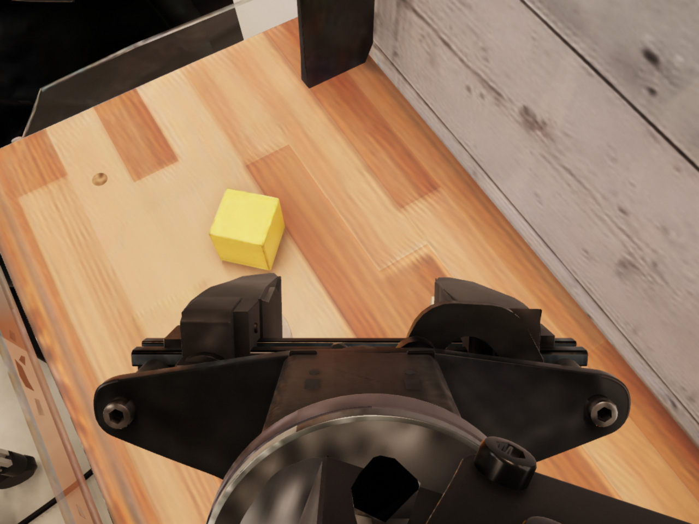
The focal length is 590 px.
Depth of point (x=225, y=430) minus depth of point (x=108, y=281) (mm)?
-203 mm
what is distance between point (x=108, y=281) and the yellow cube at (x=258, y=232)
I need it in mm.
90 mm
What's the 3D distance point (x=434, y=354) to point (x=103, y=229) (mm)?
270 mm
